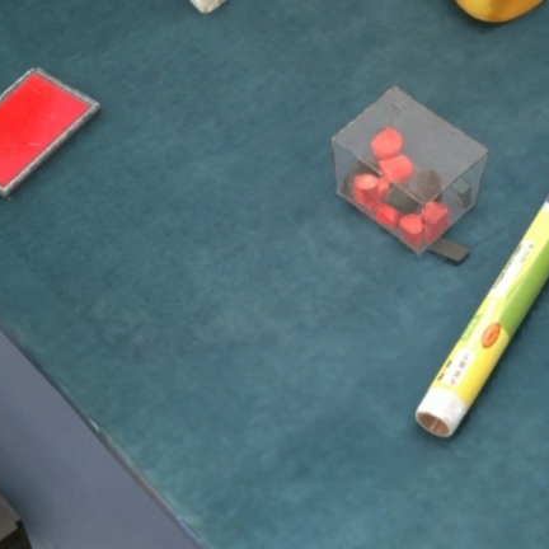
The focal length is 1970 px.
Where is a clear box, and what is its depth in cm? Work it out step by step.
Location: (403, 195)
Edge pixels: (349, 123), (465, 212)
Apparent size = √((465 - 349)² + (212 - 123)²) = 146 px
Physical size ≈ 12.9 cm
Distance from the camera = focal length · physical size / apparent size = 1970 · 12.9 / 146 = 174.1 cm
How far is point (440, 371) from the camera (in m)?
1.617
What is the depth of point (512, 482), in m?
1.584
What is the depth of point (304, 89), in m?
1.839
